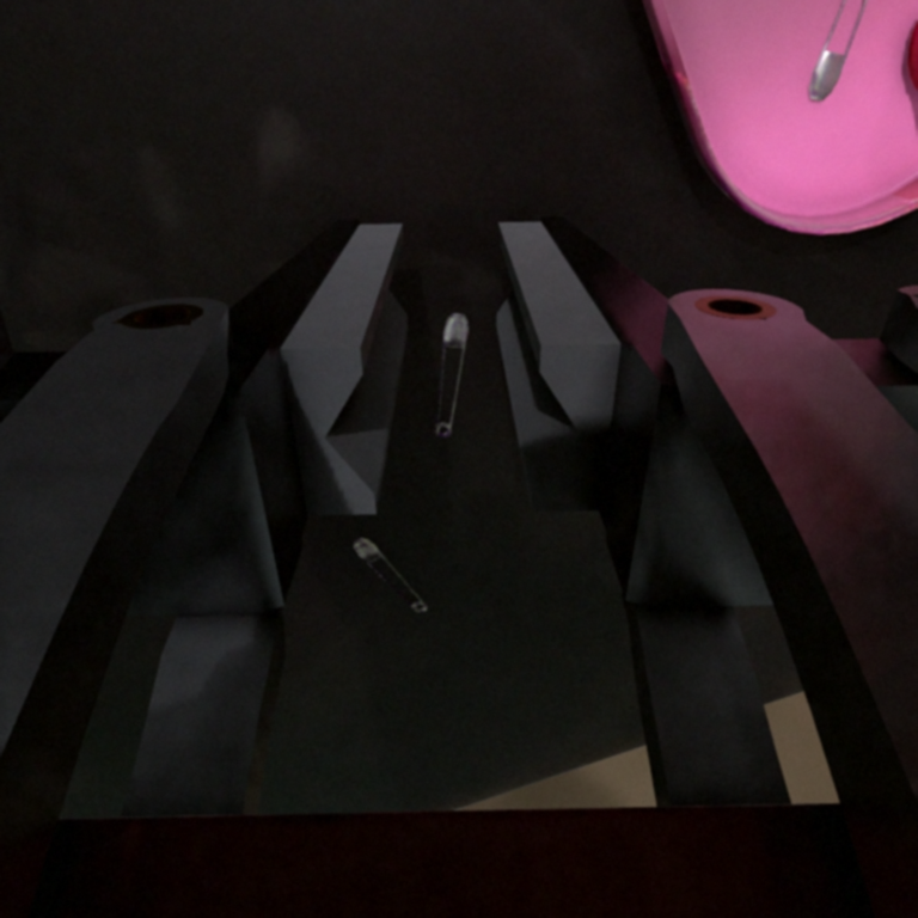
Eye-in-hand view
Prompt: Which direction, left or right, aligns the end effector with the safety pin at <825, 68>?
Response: right

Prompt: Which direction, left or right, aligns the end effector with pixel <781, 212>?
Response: right

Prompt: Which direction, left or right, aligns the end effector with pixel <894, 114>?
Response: right

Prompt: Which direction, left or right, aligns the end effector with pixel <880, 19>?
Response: right

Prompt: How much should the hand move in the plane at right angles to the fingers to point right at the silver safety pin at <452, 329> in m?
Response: right: 0.000m and down: 0.015m

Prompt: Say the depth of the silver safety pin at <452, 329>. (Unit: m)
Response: approximately 0.136m

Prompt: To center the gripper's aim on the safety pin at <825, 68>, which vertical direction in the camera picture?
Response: up

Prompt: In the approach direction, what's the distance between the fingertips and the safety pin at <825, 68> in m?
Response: approximately 0.018m

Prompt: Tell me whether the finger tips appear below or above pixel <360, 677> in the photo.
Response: above

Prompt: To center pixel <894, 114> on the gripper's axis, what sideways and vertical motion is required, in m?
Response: right: 0.084m and up: 0.026m

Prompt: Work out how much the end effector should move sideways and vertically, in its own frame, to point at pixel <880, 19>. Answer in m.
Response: right: 0.077m and up: 0.041m

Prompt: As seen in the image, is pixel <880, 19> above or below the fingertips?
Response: above

